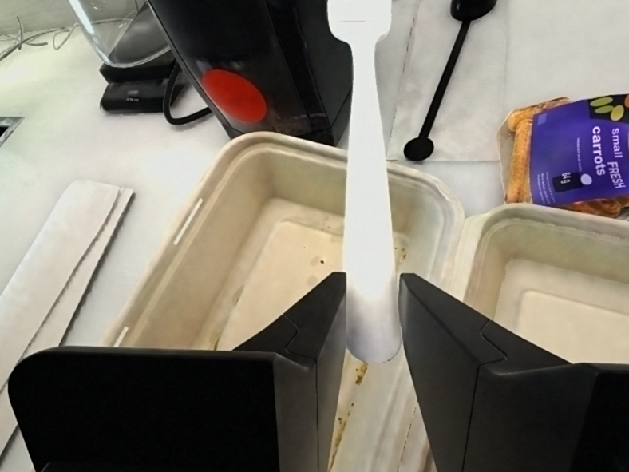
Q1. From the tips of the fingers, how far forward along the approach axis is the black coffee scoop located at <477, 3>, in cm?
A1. Something like 29.2 cm.

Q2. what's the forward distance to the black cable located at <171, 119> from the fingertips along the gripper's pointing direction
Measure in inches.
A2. Approx. 11.5 in.

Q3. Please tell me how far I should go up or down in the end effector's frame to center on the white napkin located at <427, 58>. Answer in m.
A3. The TCP, moving up or down in the gripper's frame to center on the white napkin located at <427, 58>, needs to go 0.080 m up.

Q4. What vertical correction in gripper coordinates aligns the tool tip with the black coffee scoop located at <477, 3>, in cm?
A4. The up/down move of the end effector in its own frame that lines it up with the black coffee scoop located at <477, 3> is 12.5 cm up.

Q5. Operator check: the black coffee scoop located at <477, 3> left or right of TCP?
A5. It's right for the black coffee scoop located at <477, 3>.

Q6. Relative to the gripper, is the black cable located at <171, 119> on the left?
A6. yes

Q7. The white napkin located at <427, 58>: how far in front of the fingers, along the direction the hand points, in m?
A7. Around 0.275 m forward.

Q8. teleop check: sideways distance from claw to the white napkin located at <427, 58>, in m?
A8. From here, 0.063 m to the right.

